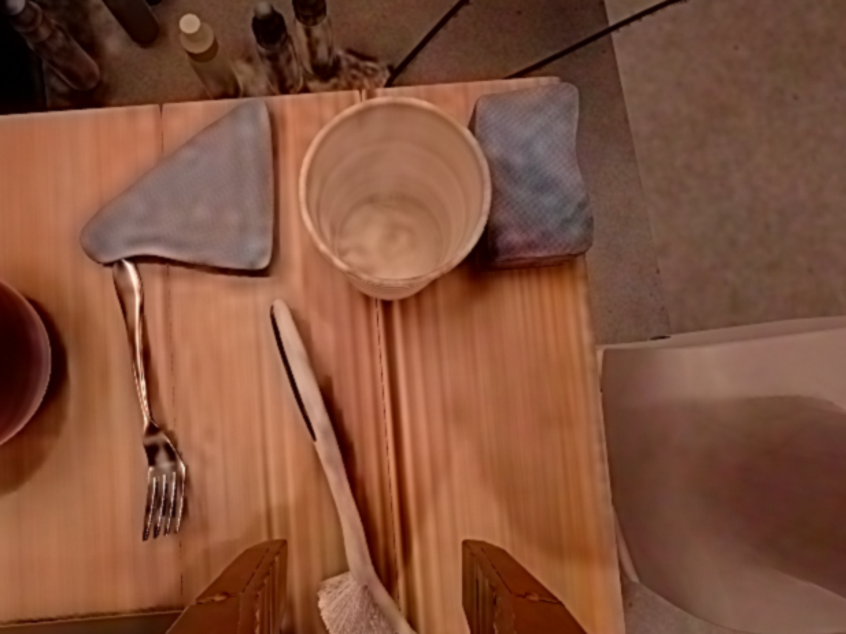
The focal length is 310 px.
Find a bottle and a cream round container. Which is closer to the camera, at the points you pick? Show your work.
Bottle: pixel (41, 40), depth ≈ 59.5 cm
Cream round container: pixel (424, 190), depth ≈ 20.7 cm
Compare the depths: 20.7 < 59.5
Answer: cream round container
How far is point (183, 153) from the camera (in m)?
0.221
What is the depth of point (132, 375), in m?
0.222
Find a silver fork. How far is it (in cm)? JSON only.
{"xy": [167, 471], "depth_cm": 21.6}
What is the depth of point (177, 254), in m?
0.215
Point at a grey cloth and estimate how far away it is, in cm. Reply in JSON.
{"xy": [198, 225], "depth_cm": 21.7}
